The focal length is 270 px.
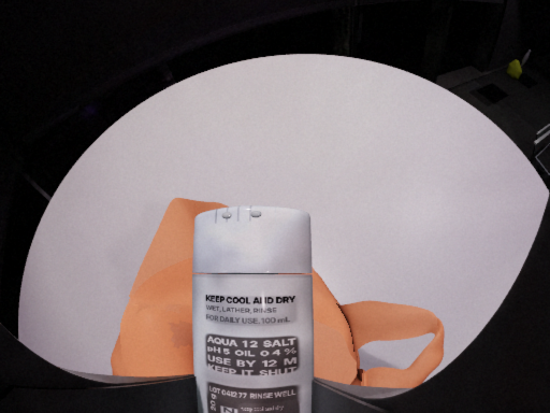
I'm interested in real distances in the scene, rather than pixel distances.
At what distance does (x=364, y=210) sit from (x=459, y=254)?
0.430 ft

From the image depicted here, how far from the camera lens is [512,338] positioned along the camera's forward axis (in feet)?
0.042

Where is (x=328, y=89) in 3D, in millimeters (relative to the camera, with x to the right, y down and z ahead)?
(98, -215, 464)

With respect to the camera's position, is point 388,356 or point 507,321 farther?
point 388,356

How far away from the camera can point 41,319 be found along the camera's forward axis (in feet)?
0.864

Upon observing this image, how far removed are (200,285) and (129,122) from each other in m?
0.518

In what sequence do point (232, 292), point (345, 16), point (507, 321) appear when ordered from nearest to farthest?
point (507, 321) < point (232, 292) < point (345, 16)

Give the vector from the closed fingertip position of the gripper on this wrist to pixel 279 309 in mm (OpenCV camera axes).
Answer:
(11, -40, -10)

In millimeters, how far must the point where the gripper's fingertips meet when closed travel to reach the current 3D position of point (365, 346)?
179

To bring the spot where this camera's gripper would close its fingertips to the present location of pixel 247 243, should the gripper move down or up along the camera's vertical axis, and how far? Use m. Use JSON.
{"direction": "up", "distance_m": 0.061}

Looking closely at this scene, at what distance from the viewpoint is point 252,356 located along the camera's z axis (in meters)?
0.078

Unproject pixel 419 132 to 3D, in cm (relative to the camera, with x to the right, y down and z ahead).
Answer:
(23.2, -11.8, 38.2)

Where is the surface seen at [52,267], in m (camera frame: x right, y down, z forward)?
(-0.343, 0.093, 0.311)

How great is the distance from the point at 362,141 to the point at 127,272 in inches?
14.62

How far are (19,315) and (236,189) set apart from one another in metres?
0.410

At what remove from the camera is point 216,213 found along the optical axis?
9.4cm

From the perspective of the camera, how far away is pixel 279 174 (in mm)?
359

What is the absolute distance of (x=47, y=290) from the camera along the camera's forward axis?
289 mm

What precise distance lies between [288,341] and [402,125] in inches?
16.23

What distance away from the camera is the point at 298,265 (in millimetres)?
90

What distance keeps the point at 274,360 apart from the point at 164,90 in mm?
601

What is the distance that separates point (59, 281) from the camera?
297 mm

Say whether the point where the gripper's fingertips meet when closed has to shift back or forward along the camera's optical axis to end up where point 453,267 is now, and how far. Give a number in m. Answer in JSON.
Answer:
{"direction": "forward", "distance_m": 0.167}

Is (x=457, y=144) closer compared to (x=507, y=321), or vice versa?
(x=507, y=321)

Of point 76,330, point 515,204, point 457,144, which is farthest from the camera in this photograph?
point 457,144

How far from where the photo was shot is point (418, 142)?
0.370 meters
